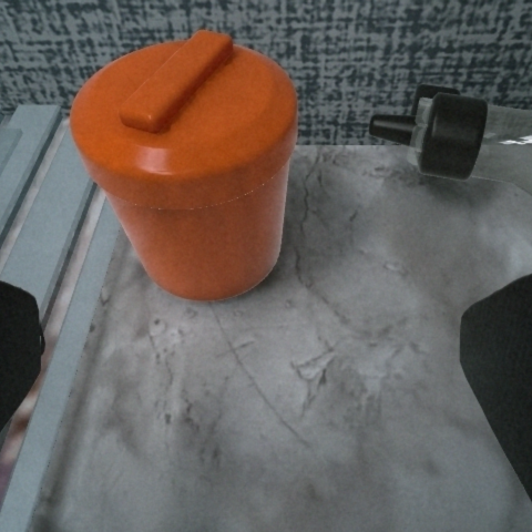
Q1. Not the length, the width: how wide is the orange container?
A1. roughly 61 millimeters

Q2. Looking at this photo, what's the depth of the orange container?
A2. Its depth is about 138 millimeters.

